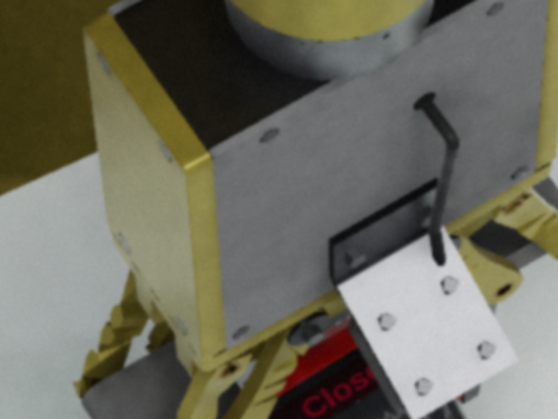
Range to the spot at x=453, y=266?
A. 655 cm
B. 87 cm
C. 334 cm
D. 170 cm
B
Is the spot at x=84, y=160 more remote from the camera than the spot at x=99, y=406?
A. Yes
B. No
A
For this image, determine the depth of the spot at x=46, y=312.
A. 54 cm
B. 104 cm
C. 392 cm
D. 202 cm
B
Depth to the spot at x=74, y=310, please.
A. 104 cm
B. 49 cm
A
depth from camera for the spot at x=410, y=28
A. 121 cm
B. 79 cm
B
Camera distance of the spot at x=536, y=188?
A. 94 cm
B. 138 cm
A
